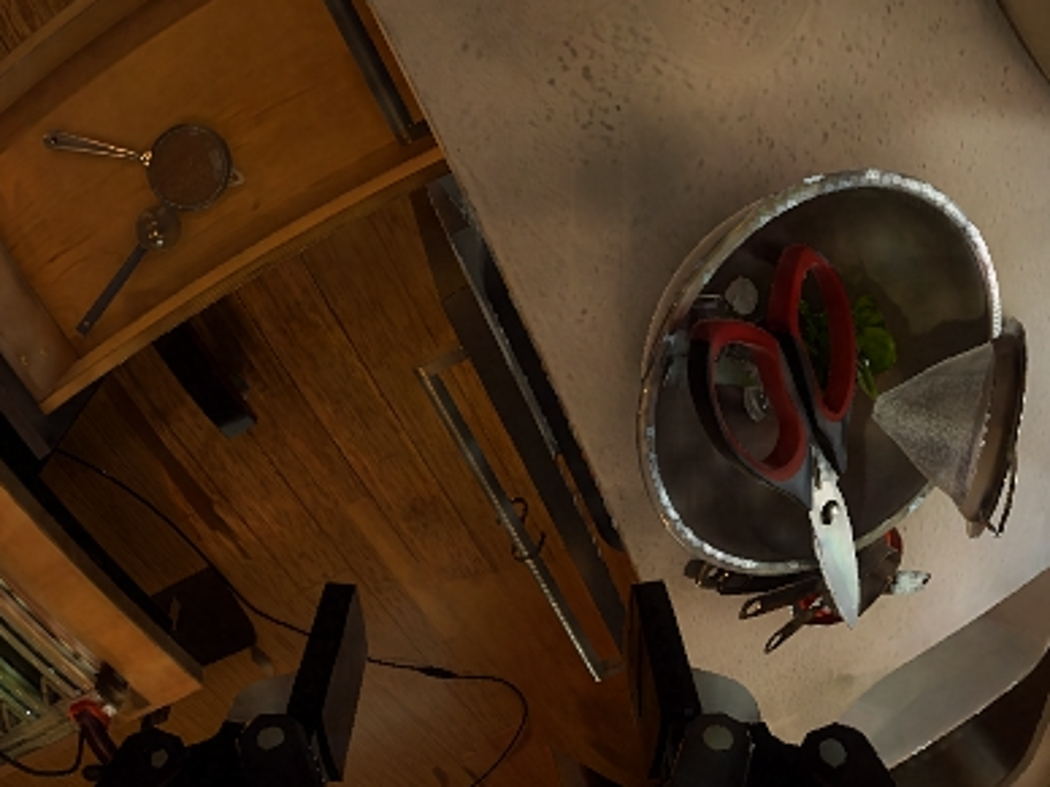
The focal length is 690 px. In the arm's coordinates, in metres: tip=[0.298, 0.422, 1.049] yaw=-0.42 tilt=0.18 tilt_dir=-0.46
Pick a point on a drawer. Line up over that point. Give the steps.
Drawer: at (404, 133)
Going straight down, the gripper lands at: (388, 149)
Gap right in the picture: about -0.005 m, after correcting for the viewing angle (in raw pixels, the point is right of the landing spot)
Gap up in the picture: about 0.080 m
Picture right, in the arm's axes = (cos(yaw), sin(yaw)) = (cos(-0.42), sin(-0.42)) = (0.913, -0.408)
Picture up, in the arm's axes = (-sin(yaw), cos(yaw)) = (0.408, 0.913)
Move = gap right * picture right + gap up * picture up = -0.005 * (0.913, -0.408) + 0.080 * (0.408, 0.913) = (0.028, 0.075) m
Target = tip + move = (0.298, 0.422) + (0.028, 0.075) = (0.326, 0.497) m
Length of the move = sqrt(0.028^2 + 0.075^2) = 0.080 m
Lined up before the move (within 0.02 m)? 0.080 >= 0.02, so no
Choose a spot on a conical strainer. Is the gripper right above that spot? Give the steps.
Conical strainer: at (983, 390)
Going straight down, the gripper lands at: (388, 149)
Gap right in the picture: about 0.212 m
Gap up in the picture: about 0.008 m, after correcting for the viewing angle (in raw pixels, the point is below the landing spot)
Picture right, in the arm's axes = (cos(yaw), sin(yaw)) = (cos(-0.42), sin(-0.42)) = (0.913, -0.408)
Picture up, in the arm's axes = (-sin(yaw), cos(yaw)) = (0.408, 0.913)
Move = gap right * picture right + gap up * picture up = 0.212 * (0.913, -0.408) + 0.008 * (0.408, 0.913) = (0.197, -0.079) m
Target = tip + move = (0.298, 0.422) + (0.197, -0.079) = (0.495, 0.343) m
Length of the move = sqrt(0.197^2 + (-0.079)^2) = 0.212 m
Lined up (within 0.02 m)? 0.212 >= 0.02, so no
